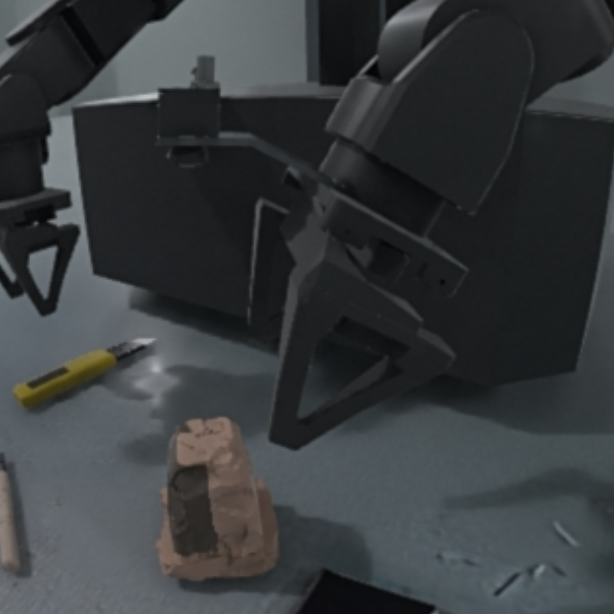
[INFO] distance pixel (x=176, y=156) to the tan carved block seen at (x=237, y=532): 200 millimetres.
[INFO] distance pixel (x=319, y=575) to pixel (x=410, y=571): 57 millimetres.
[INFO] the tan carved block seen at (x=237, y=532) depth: 287 millimetres.
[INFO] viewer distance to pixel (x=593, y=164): 353 millimetres.
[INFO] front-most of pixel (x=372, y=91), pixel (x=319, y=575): Pixel (x=372, y=91).
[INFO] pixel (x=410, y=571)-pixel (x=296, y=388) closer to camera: Pixel (x=296, y=388).
